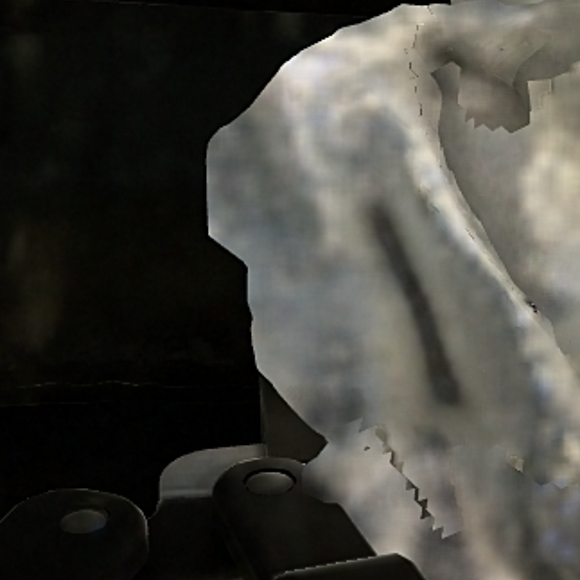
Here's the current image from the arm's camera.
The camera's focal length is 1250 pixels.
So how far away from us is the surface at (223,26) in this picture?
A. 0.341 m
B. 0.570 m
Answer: B
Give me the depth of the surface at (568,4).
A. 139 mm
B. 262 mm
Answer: A
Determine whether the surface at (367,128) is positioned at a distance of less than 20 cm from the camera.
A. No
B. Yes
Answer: B
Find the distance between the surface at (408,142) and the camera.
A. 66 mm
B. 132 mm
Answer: B
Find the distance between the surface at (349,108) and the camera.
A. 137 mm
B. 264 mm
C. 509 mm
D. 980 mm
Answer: A
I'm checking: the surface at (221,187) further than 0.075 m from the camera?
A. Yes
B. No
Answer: A
